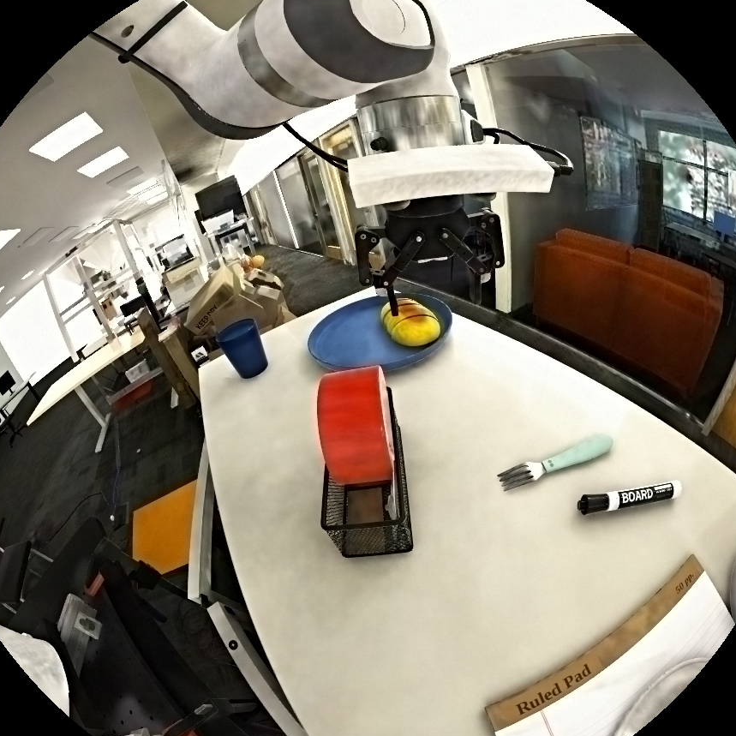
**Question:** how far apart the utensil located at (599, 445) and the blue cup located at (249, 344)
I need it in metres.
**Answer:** 0.491

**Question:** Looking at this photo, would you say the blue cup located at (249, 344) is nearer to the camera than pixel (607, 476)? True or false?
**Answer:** False

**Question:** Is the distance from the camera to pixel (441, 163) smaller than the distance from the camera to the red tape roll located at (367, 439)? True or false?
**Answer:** True

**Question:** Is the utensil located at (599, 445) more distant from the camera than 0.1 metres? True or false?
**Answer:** True

